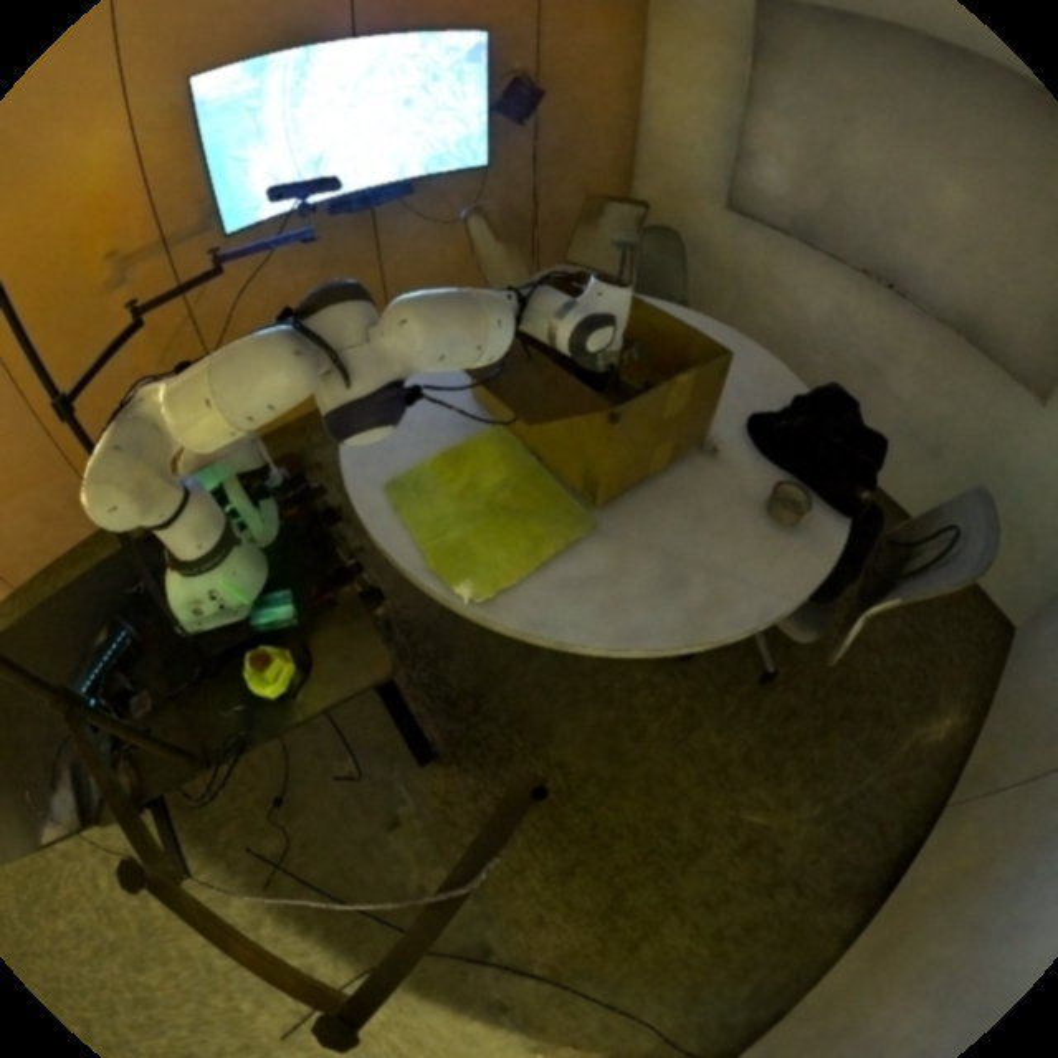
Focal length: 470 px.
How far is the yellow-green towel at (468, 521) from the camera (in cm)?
98.4
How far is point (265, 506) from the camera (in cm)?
79.3
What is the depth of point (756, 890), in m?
1.007
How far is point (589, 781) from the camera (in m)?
1.252
